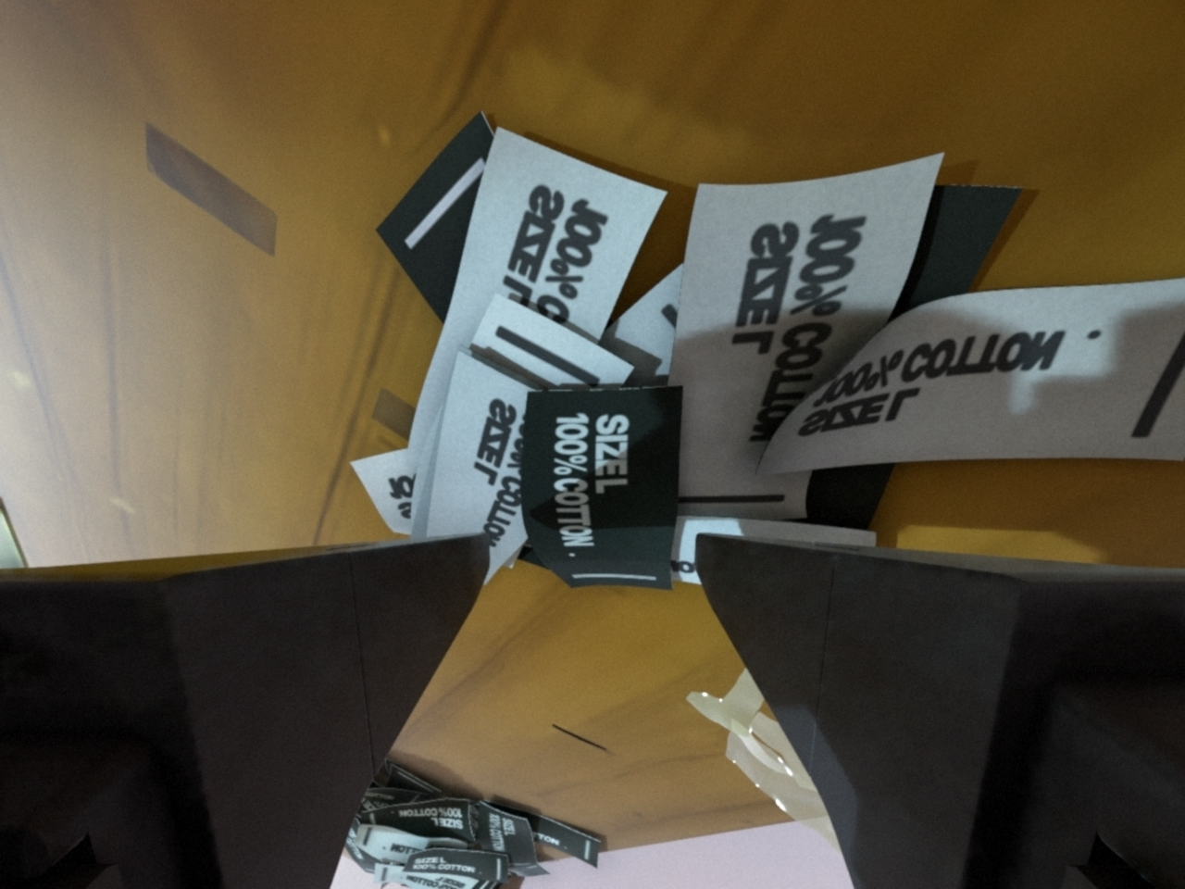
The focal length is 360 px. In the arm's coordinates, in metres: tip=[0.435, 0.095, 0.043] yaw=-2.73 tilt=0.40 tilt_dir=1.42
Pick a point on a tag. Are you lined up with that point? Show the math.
Tag: at (443, 857)
Spot straight below the gripper: (600, 520)
Offset right in the picture ≈ -0.133 m
Offset up in the picture ≈ -0.390 m
Picture right, in the arm's axes = (cos(yaw), sin(yaw)) = (cos(-2.73), sin(-2.73)) = (-0.916, -0.400)
Picture up, in the arm's axes = (-sin(yaw), cos(yaw)) = (0.400, -0.916)
Move = offset right * picture right + offset up * picture up = -0.133 * (-0.916, -0.400) + (-0.390) * (0.400, -0.916) = (-0.034, 0.410) m
New position = tip + move = (0.435, 0.095) + (-0.034, 0.410) = (0.401, 0.505) m
Length of the move = sqrt((-0.034)^2 + 0.410^2) = 0.411 m
Lined up (within 0.02 m)? 0.411 >= 0.02, so no
